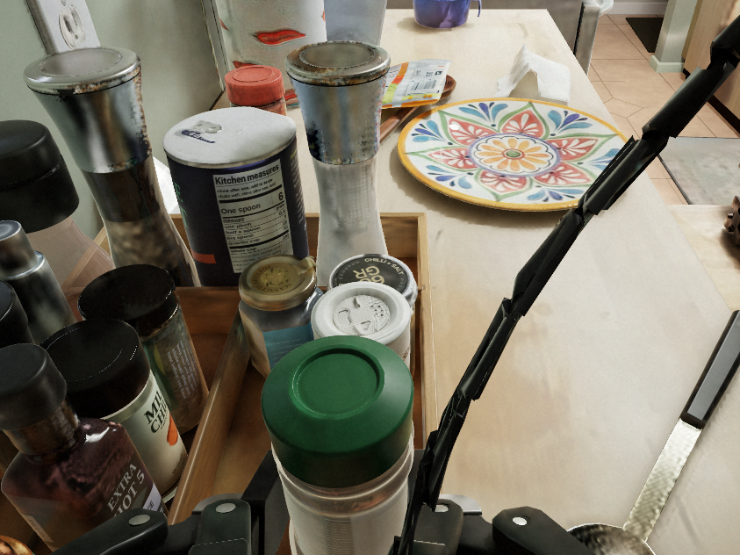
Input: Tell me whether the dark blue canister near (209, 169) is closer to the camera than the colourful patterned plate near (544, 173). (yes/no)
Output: yes
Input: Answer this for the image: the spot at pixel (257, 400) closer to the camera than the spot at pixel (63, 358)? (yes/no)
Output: no
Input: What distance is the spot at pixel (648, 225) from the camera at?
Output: The depth of the spot at pixel (648, 225) is 542 mm.
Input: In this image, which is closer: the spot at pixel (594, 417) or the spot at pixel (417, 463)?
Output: Of the two, the spot at pixel (594, 417) and the spot at pixel (417, 463), the one nearest the camera is the spot at pixel (417, 463).
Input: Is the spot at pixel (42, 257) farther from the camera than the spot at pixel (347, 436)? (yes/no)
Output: yes
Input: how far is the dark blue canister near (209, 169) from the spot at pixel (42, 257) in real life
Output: The straight-line distance between the spot at pixel (42, 257) and the dark blue canister near (209, 169) is 104 mm.
